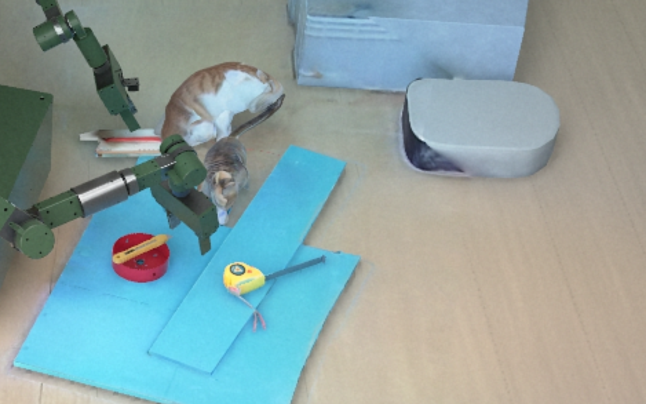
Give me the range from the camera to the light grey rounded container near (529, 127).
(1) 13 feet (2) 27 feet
(1)
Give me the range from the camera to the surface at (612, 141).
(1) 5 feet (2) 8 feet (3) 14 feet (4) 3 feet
(3)
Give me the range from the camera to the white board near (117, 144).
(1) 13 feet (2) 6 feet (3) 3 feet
(1)
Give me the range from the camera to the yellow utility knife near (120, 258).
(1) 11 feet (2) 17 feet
(1)
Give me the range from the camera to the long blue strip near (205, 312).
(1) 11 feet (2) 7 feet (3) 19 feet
(1)
